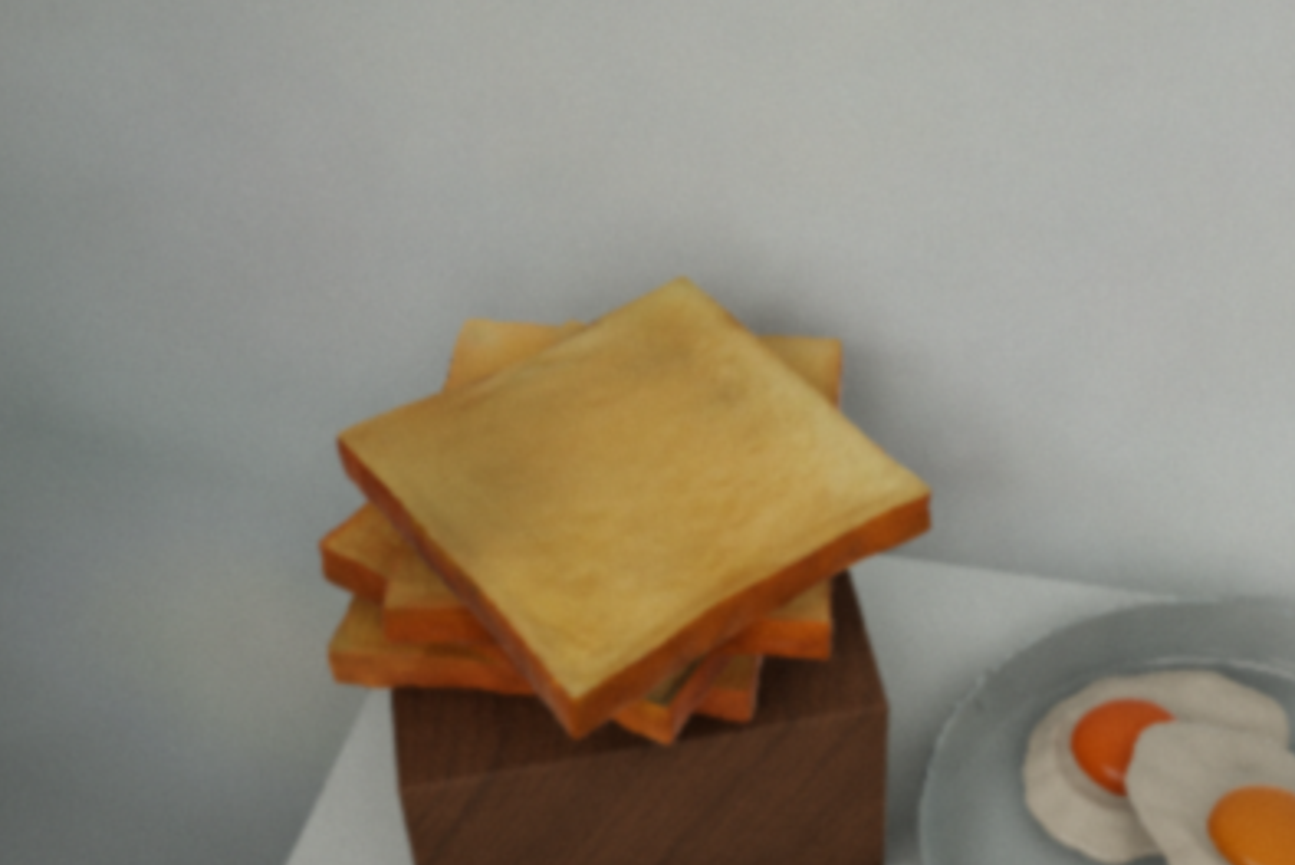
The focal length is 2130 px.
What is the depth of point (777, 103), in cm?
61.9
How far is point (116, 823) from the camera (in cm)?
92.4
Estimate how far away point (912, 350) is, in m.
0.672
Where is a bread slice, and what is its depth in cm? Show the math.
Position in the image: (560, 534)
Edge pixels: (450, 590), (804, 379)
Size in the image = √((804 − 450)² + (590 − 379)²) = 412 px
True size ≈ 11.5 cm
Distance = focal length × true size ÷ size in the image = 2130 × 11.5 ÷ 412 = 59.5 cm
